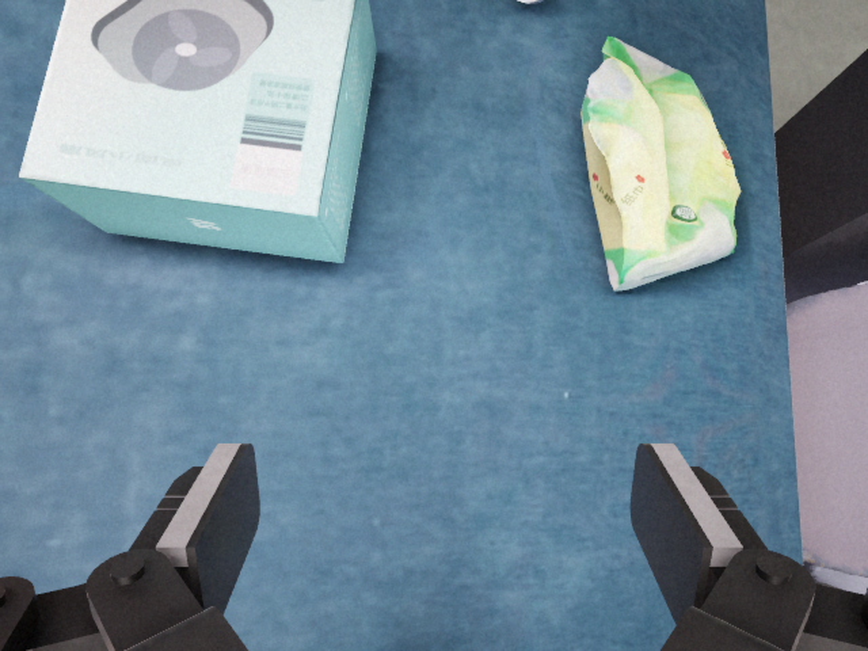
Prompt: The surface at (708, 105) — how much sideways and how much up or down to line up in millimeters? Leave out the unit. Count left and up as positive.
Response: [-193, +70]

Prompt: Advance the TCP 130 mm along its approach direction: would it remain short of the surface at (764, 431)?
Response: Yes

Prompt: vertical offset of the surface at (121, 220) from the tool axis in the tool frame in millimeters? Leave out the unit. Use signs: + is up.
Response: +3

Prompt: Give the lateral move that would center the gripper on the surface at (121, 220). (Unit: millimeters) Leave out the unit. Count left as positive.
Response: +201

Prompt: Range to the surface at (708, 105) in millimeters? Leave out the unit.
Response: 467

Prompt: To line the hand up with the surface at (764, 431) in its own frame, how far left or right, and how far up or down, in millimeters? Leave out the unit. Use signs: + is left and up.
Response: [-213, -129]

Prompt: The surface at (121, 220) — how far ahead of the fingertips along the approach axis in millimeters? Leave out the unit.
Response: 280

